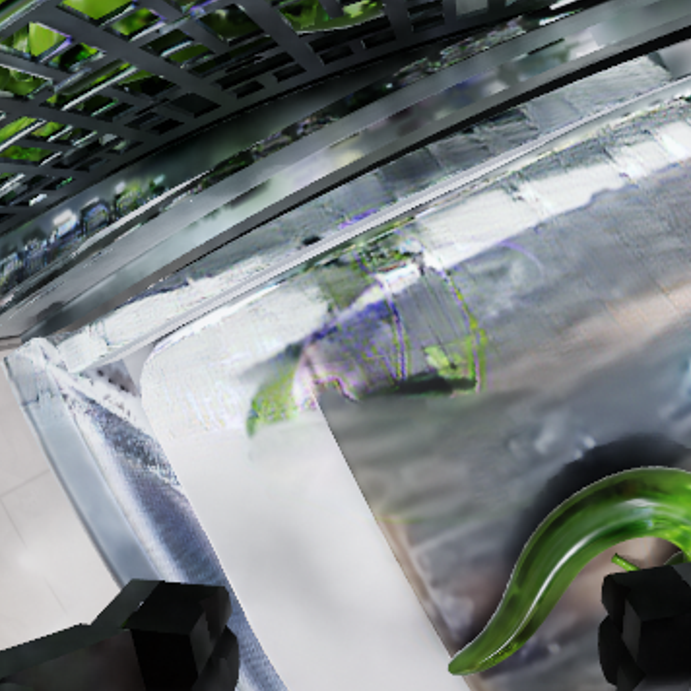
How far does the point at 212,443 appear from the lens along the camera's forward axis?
0.313m

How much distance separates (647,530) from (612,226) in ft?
0.484

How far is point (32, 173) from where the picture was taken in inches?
10.29

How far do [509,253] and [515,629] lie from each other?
180 millimetres

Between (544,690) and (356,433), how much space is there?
0.588ft

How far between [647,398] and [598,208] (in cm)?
9.8

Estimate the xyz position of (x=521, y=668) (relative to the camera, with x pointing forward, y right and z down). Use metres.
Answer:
(0.301, 0.090, 0.176)

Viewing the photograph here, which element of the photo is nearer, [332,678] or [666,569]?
[666,569]

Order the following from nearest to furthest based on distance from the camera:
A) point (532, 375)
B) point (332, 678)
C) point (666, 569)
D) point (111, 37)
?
point (666, 569) → point (111, 37) → point (532, 375) → point (332, 678)

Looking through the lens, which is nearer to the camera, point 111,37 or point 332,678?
point 111,37

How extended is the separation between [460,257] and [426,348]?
0.152ft

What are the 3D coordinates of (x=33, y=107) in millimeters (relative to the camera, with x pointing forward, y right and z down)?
(195, -113, -82)

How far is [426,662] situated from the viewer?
32.1cm

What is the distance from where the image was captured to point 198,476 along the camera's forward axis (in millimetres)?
316

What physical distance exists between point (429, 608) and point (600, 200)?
223 millimetres

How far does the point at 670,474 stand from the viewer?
258 mm

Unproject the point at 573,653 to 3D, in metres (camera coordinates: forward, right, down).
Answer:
(0.297, 0.118, 0.169)

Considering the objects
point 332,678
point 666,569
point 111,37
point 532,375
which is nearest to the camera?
point 666,569

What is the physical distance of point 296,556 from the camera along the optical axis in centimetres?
31.9

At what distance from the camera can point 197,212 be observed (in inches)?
11.90

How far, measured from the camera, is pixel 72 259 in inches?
11.58

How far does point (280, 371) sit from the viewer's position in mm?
305

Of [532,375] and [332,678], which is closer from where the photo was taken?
[532,375]
